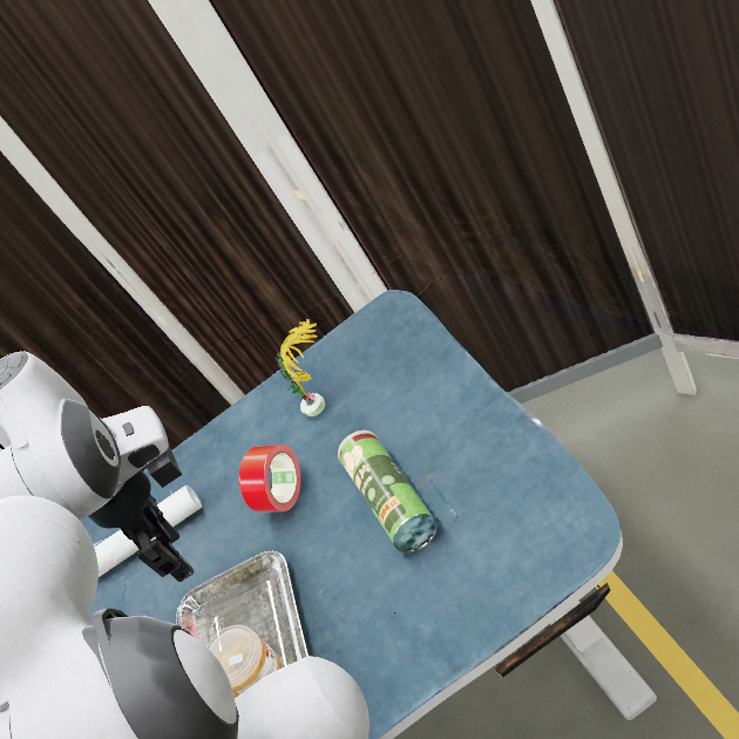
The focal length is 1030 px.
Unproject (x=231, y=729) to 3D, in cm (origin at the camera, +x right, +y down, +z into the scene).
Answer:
(-8.3, 21.7, 62.5)

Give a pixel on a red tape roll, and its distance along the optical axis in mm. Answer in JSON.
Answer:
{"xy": [259, 502], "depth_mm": 1546}

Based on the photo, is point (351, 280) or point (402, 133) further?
point (351, 280)

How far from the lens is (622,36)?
1.619 metres

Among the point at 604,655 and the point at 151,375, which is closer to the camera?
the point at 604,655

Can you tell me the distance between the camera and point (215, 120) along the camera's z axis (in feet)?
5.672

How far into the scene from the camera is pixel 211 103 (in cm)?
170.1

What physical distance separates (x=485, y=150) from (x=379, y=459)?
646mm

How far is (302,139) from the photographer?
1778 mm

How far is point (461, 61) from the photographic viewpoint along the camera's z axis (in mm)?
1711

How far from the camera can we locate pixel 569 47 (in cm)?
169.0

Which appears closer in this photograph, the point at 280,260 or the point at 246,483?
the point at 246,483

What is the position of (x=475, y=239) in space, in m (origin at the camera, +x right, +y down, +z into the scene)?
(0.203, -0.247, 1.968)

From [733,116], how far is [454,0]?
0.482 m

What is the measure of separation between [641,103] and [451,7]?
355mm

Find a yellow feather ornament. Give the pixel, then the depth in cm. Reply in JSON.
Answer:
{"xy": [313, 408], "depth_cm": 168.9}

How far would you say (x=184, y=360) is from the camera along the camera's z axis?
229.4 cm

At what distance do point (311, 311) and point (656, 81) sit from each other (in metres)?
0.797

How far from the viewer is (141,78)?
1701mm
